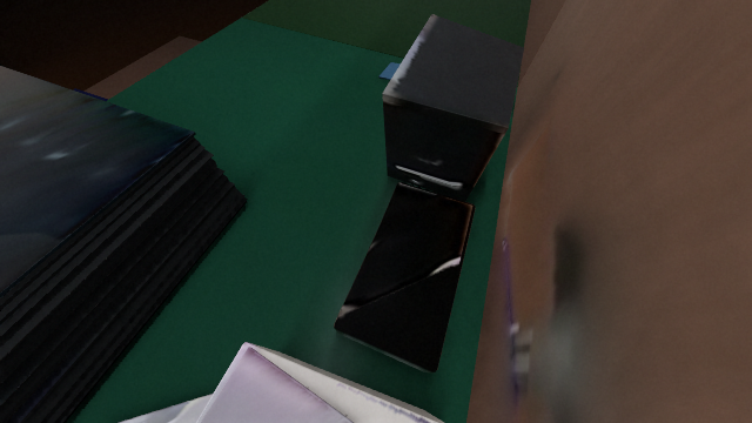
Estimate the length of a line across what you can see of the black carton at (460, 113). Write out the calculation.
Actual size ≈ 17.5 cm
Edges: (386, 86), (506, 130)
Apparent size = √((506 − 386)² + (130 − 86)²) = 128 px
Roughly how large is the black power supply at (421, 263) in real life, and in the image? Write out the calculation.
Actual size ≈ 25.2 cm
Edges: (382, 353), (452, 197)
Apparent size = √((452 − 382)² + (353 − 197)²) = 171 px
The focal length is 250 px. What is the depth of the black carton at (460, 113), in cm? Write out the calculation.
Depth = focal length × actual size / apparent size = 250 × 17.5 / 128 = 34.2 cm
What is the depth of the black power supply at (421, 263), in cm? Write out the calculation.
Depth = focal length × actual size / apparent size = 250 × 25.2 / 171 = 36.8 cm
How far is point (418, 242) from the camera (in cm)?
37.6
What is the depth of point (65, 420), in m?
0.289
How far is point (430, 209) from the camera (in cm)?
40.4
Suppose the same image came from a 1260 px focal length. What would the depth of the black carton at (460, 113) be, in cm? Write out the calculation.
Depth = focal length × actual size / apparent size = 1260 × 17.5 / 128 = 172.3 cm
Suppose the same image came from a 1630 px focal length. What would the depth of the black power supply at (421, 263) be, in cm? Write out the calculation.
Depth = focal length × actual size / apparent size = 1630 × 25.2 / 171 = 240.2 cm
